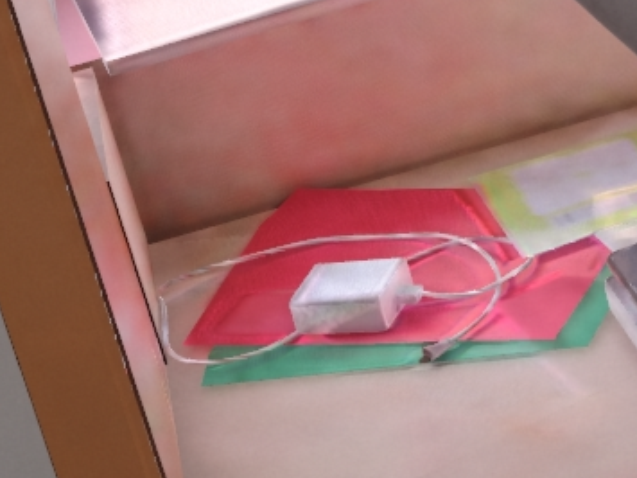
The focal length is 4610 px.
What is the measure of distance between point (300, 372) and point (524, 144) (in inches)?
12.80

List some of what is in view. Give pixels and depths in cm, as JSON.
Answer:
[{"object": "red paper sheet", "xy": [436, 205], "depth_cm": 349.0}, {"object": "white charger", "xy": [350, 286], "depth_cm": 335.5}]

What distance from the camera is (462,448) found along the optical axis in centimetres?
319.0

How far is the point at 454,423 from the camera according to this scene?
3.222m

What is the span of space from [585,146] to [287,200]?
0.233 meters

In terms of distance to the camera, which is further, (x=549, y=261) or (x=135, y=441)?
(x=549, y=261)

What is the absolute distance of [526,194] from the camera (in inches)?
136.23

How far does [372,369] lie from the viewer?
331.5cm

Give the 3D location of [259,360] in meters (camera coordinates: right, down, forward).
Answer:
(-0.043, 0.088, 3.362)

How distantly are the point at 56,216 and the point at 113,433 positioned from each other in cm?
16.6

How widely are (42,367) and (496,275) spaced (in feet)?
1.548

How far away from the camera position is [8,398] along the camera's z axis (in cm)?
305.2

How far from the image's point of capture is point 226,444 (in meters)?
3.276

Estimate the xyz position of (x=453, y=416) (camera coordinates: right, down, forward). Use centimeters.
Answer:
(9.4, 12.4, 323.0)

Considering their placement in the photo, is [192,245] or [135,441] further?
[192,245]

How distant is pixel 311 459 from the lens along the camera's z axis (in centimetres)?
322.9

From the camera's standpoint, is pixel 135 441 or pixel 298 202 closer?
pixel 135 441

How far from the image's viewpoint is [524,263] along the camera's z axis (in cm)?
337.0
